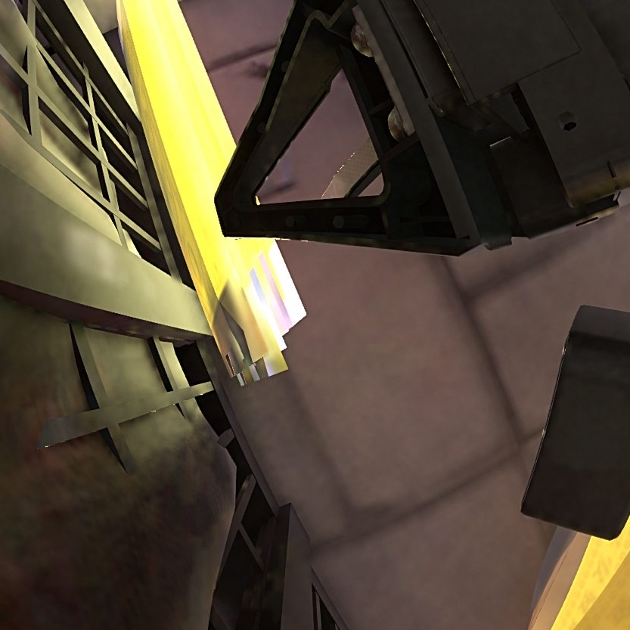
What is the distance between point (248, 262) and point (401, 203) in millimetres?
67

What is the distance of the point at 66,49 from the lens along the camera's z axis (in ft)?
0.433

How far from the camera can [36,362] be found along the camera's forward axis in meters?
0.066

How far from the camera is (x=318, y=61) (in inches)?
3.15

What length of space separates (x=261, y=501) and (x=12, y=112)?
0.624 ft

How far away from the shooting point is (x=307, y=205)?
8.7 centimetres

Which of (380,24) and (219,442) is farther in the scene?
(219,442)

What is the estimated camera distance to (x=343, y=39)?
7.7cm

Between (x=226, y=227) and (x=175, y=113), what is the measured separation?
0.047 metres

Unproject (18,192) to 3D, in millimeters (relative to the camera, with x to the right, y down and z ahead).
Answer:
(-58, -23, 66)

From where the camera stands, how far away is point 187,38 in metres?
0.144

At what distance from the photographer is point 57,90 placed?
4.80 inches

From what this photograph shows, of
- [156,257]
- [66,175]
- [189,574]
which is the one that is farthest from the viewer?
[156,257]

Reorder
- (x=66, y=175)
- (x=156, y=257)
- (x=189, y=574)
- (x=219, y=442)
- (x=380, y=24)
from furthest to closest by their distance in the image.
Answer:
(x=156, y=257), (x=219, y=442), (x=66, y=175), (x=189, y=574), (x=380, y=24)

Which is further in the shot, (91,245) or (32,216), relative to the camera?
(91,245)

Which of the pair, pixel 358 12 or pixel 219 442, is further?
pixel 219 442

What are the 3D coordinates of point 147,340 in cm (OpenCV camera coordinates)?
(-6.0, 1.0, 14.3)

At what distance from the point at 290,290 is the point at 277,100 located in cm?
6.3

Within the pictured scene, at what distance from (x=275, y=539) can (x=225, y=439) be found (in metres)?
0.050

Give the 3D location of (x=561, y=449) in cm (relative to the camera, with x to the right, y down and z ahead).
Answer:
(4.5, 2.6, 6.6)

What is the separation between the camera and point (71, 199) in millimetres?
109

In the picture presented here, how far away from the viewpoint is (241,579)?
0.623ft

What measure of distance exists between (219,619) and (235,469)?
0.276 feet
